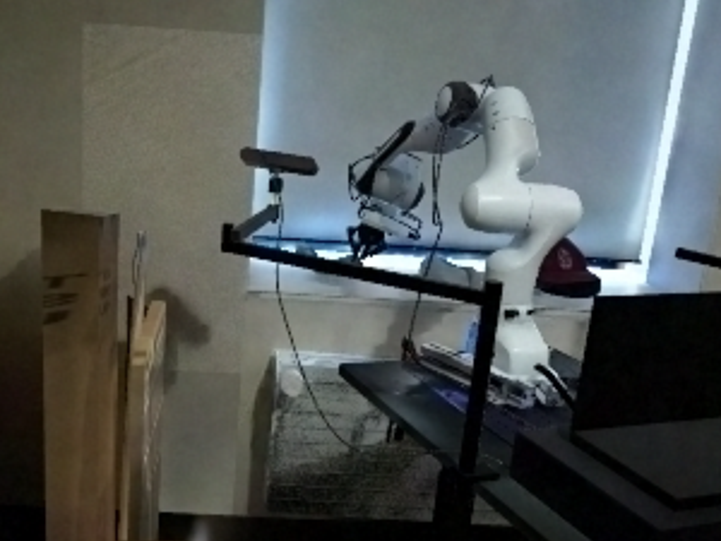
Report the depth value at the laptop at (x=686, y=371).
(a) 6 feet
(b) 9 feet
a

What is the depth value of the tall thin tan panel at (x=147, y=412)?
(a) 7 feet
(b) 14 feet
a

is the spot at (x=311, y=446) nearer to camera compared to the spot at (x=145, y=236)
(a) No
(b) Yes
a

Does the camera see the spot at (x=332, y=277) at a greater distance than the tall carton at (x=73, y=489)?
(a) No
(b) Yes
b

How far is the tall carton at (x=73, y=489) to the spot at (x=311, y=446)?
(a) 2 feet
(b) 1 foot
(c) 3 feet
a

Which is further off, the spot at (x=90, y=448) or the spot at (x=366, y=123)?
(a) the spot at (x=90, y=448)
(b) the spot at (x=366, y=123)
b

